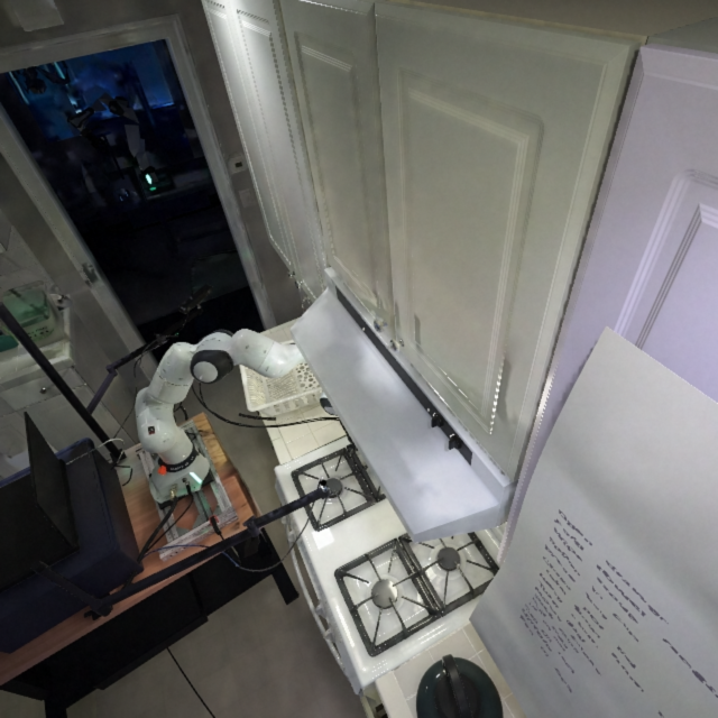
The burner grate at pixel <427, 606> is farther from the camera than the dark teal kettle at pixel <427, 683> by 18 cm.
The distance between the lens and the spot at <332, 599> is 135 cm.
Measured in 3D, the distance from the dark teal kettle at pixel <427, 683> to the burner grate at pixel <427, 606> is 20 cm.
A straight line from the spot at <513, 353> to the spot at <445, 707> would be 96 cm long.
